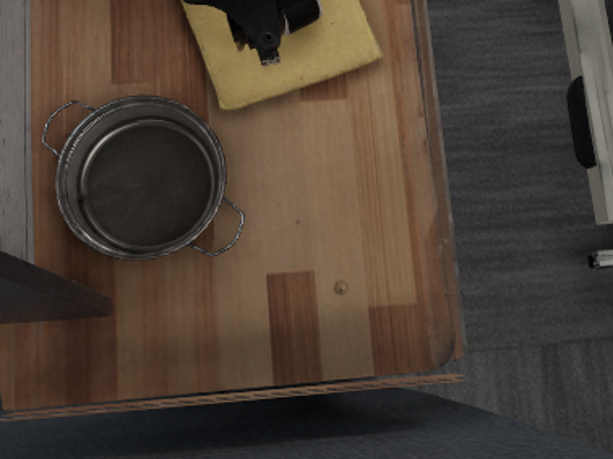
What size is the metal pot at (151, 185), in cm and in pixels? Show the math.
True size ≈ 10.1 cm
Opposite edges: (55, 184), (226, 172)
Size in pixels = √((226 - 55)² + (184 - 172)²) = 171 px
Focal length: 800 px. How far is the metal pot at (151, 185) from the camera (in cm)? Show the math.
Distance = focal length · true size / size in pixels = 800 · 10.1 / 171 = 47.3 cm
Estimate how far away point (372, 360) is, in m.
0.486
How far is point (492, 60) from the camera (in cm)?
117.4
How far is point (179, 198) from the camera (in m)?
0.500
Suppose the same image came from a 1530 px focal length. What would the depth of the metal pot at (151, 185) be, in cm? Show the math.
Distance = focal length · true size / size in pixels = 1530 · 10.1 / 171 = 90.4 cm
